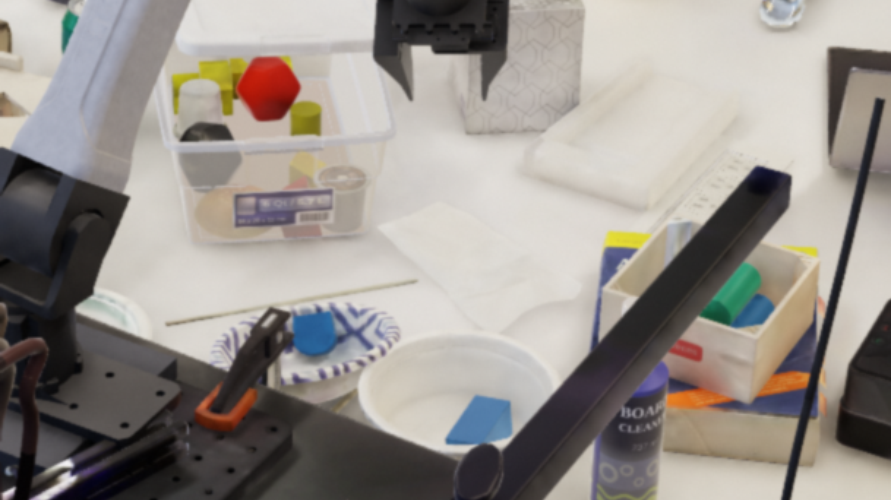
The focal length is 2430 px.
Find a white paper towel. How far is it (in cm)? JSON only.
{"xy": [432, 243], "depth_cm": 210.7}
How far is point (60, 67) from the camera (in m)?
1.58
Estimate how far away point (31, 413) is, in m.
1.21
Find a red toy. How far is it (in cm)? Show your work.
Position in the image: (264, 79)
Opposite edges: (246, 109), (289, 66)
Size in the image = √((289 − 246)² + (109 − 66)²) = 61 px
True size ≈ 5.6 cm
Depth = focal length × true size / size in the image = 2430 × 5.6 / 61 = 223.1 cm
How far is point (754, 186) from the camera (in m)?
1.18
